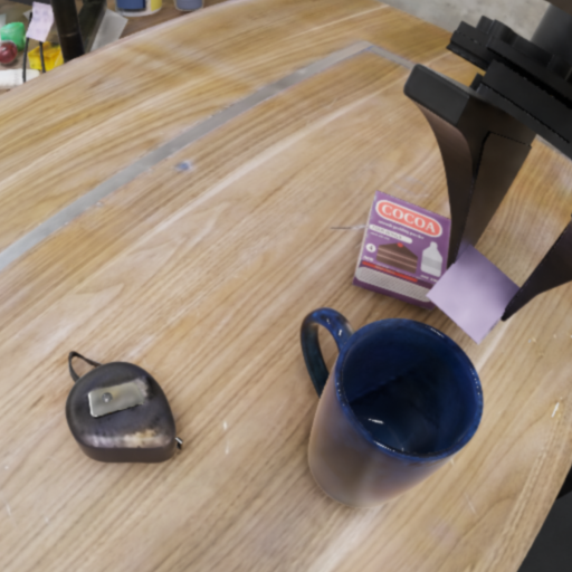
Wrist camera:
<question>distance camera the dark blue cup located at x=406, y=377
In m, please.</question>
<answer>0.316</answer>
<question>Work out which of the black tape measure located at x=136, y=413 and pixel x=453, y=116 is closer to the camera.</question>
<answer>pixel x=453, y=116</answer>
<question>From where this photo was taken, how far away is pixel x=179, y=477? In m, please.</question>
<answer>0.314</answer>
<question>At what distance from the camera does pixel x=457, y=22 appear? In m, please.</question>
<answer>0.854</answer>
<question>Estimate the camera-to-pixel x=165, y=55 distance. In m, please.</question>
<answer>0.664</answer>
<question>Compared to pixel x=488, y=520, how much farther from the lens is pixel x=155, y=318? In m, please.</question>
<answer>0.066</answer>
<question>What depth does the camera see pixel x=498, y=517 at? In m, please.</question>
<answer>0.325</answer>
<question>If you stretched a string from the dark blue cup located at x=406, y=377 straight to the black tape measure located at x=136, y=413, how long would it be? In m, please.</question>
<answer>0.166</answer>
